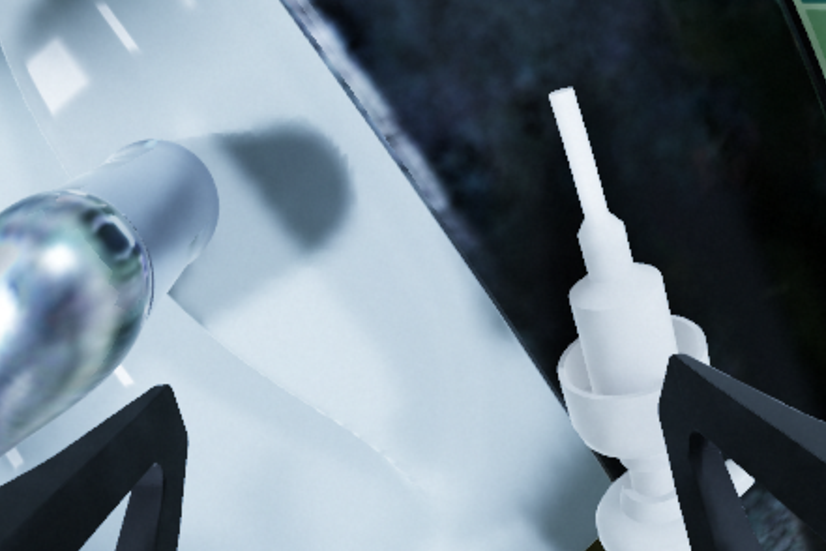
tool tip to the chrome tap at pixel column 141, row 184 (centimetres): 11.5
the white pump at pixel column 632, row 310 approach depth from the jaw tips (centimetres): 3.9
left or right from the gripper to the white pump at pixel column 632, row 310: right
